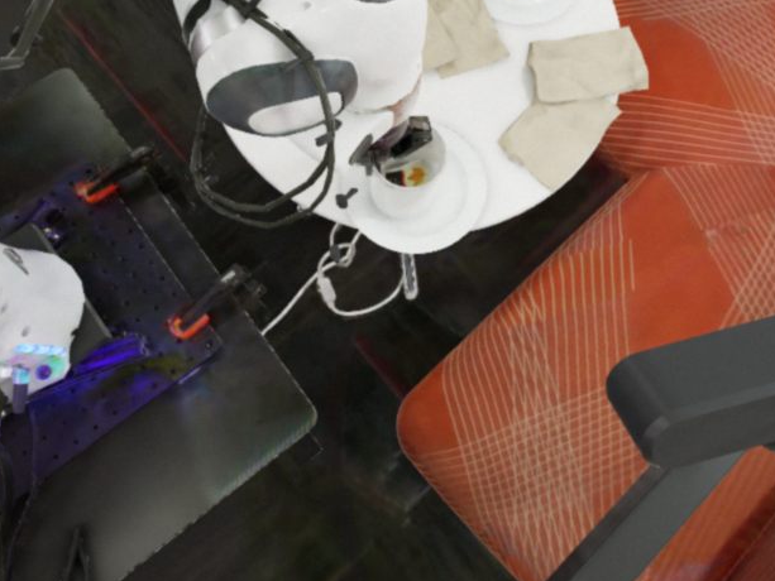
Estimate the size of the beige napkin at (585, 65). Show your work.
Physical size ≈ 16.7 cm
Edges: (532, 74), (643, 56)
Apparent size = √((643 - 532)² + (74 - 56)²) = 112 px
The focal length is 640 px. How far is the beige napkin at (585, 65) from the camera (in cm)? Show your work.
Depth = focal length · physical size / apparent size = 640 · 16.7 / 112 = 95.4 cm
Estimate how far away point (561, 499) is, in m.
0.997
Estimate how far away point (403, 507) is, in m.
1.423
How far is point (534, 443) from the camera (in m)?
1.019
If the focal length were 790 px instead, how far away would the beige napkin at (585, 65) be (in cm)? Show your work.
Depth = focal length · physical size / apparent size = 790 · 16.7 / 112 = 117.8 cm
